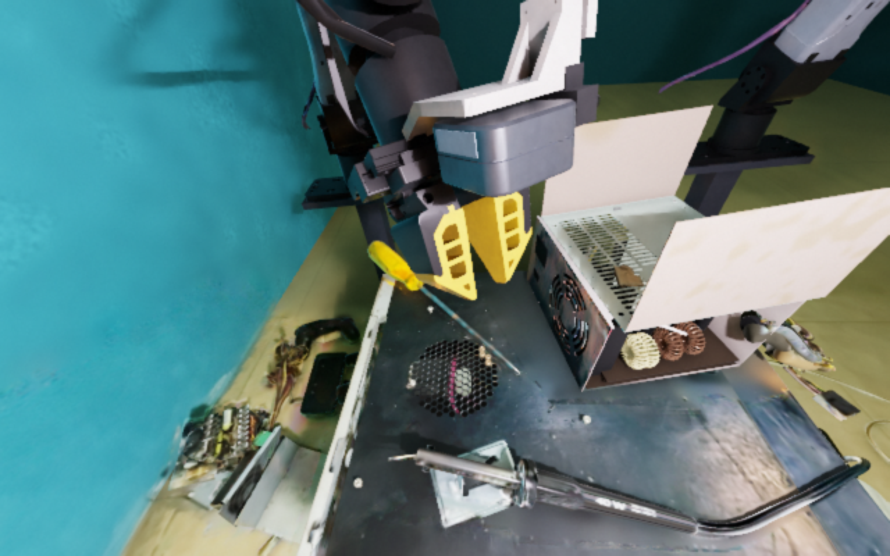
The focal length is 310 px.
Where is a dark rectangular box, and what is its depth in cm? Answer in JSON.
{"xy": [320, 406], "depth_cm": 70.6}
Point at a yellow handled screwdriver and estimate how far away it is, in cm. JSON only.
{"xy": [390, 260], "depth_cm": 38.4}
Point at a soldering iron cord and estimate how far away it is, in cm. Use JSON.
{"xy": [790, 503], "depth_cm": 19.6}
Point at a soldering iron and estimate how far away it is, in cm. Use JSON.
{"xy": [549, 484], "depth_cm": 19.5}
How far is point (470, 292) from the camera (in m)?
0.19
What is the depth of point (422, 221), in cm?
15.9
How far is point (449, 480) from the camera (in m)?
0.23
